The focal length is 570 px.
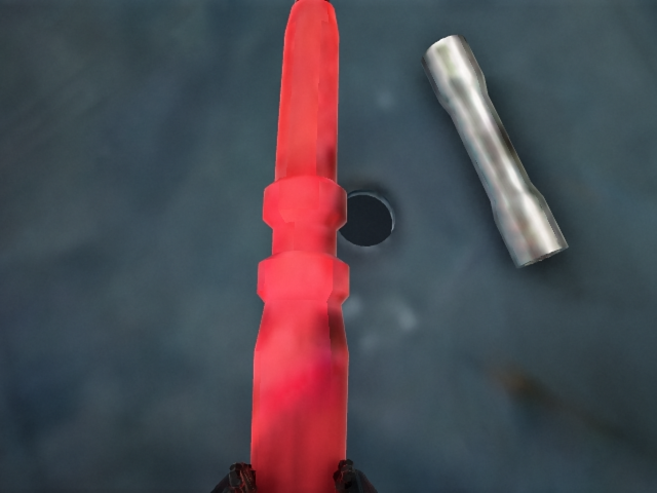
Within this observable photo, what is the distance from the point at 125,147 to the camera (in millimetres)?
180

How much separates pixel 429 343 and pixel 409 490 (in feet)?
0.133

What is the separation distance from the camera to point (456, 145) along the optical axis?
0.182 meters

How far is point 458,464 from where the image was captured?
0.517 feet

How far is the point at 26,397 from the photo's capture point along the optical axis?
15.9 cm

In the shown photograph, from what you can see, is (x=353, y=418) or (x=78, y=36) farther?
(x=78, y=36)

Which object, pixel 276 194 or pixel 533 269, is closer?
pixel 276 194

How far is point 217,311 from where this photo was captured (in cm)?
16.7

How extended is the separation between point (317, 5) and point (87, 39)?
0.385 ft

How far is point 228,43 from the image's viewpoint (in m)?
0.190

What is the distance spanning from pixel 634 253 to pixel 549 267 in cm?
2.7

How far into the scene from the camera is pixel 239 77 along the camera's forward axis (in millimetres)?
187

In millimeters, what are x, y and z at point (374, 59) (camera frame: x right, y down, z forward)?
(15, -62, 189)

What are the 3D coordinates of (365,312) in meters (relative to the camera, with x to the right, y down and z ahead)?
(0.011, 0.020, 0.168)

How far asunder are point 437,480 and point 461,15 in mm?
148

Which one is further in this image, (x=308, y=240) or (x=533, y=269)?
(x=533, y=269)

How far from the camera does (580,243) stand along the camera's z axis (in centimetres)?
17.4

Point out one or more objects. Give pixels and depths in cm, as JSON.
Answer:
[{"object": "metal tube socket", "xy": [460, 68], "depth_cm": 16.8}]
